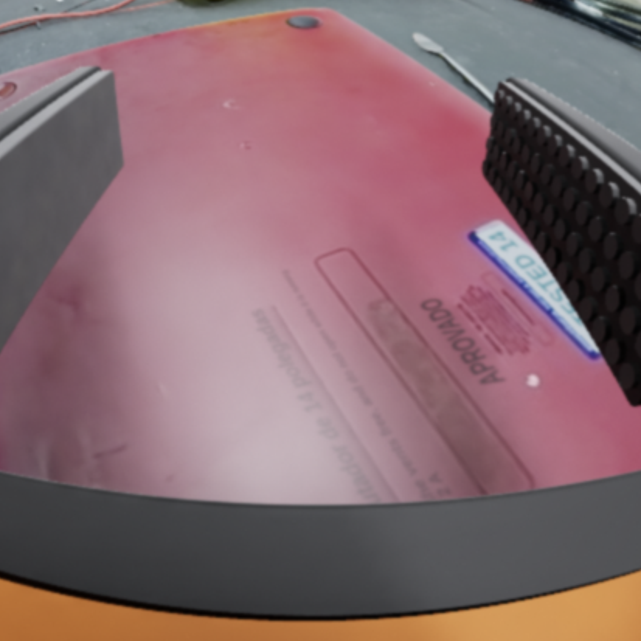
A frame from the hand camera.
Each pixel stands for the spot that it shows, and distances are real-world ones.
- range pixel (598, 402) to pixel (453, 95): 14.8 cm.
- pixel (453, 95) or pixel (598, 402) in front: Pixel (598, 402).
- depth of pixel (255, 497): 9.8 cm.
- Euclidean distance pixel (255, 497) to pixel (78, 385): 4.7 cm.
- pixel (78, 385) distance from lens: 10.8 cm.
